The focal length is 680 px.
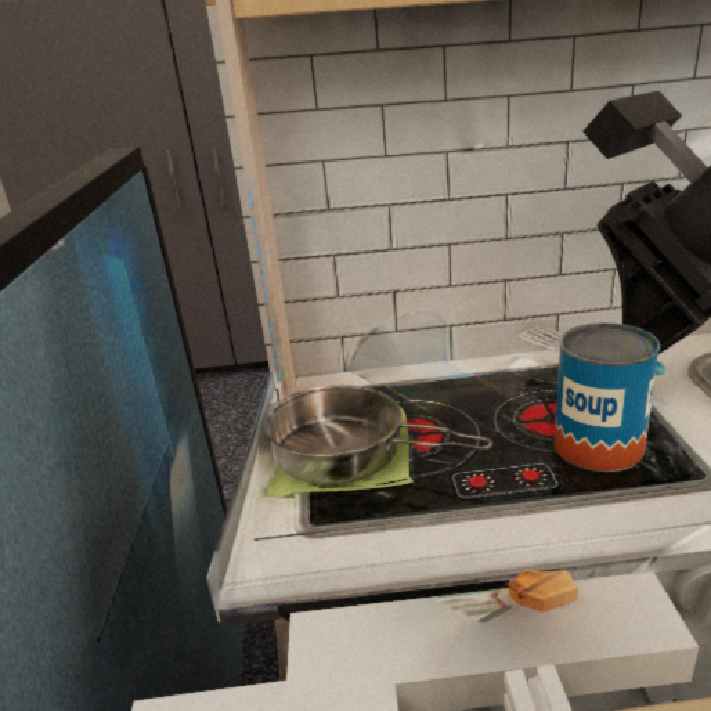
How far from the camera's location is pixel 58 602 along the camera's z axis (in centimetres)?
42.9

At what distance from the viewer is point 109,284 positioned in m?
0.61

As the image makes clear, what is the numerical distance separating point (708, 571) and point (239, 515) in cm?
28.7

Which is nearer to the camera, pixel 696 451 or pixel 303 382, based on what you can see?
pixel 696 451

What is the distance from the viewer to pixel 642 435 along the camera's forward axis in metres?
0.45

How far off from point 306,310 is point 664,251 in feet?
0.98

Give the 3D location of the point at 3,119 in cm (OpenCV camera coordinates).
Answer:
(-75.2, -50.2, 154.7)

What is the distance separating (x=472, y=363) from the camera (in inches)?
24.74

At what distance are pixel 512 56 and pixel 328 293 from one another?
23.8 centimetres

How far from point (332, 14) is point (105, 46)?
1.17 metres

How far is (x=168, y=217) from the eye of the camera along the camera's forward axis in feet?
5.42

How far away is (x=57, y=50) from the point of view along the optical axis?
1497 millimetres

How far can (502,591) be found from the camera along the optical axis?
11.29 inches

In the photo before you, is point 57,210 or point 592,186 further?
point 592,186

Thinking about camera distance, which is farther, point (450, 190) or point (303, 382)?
point (303, 382)

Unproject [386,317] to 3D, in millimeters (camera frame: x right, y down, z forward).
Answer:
(29, -33, 616)

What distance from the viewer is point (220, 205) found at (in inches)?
64.80
